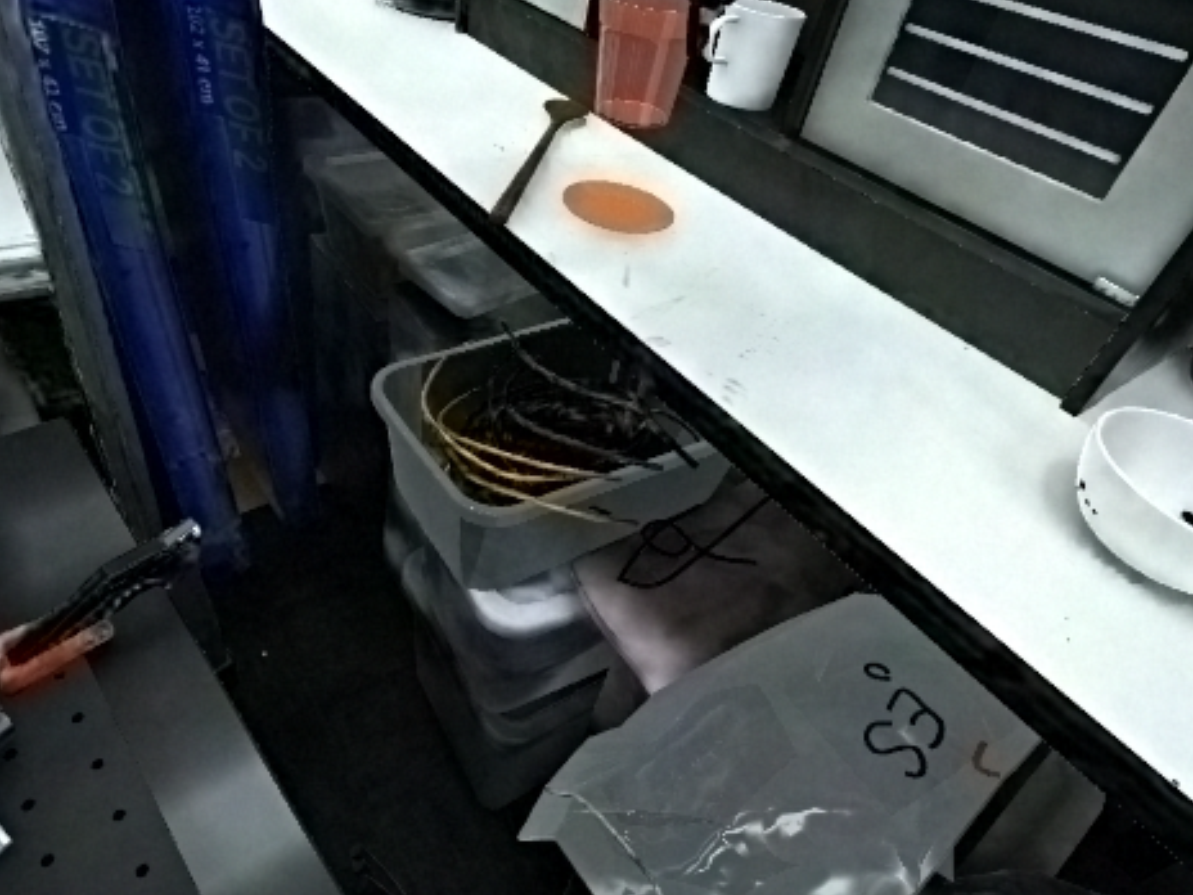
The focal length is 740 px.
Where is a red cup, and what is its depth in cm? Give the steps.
Position in the image: (656, 60)
Opposite edges: (599, 55), (686, 60)
Size in pixels = √((686 − 599)² + (60 − 55)²) = 87 px
Physical size ≈ 6.2 cm
Depth = focal length × physical size / size in pixels = 740 × 6.2 / 87 = 52.7 cm
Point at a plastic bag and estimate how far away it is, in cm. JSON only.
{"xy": [749, 793], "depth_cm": 36.7}
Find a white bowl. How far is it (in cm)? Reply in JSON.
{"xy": [1145, 528], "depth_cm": 37.2}
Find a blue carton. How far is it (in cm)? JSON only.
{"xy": [209, 150], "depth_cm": 86.4}
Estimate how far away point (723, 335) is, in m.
0.525
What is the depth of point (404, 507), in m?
1.185
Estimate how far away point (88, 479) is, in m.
0.442
